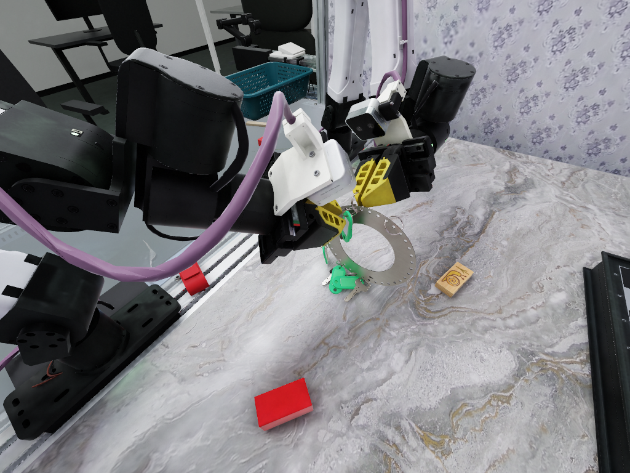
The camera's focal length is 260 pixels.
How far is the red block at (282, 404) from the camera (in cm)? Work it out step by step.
Real size ~ 5.9 cm
Edge pixels: (257, 415), (308, 394)
Size in the image = sqrt((308 - 257)**2 + (415 - 394)**2) = 55 px
Depth = focal length * real size / size in the image = 260 * 5.9 / 55 = 27.9 cm
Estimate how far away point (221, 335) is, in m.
0.375
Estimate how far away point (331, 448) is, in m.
0.283
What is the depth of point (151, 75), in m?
0.151
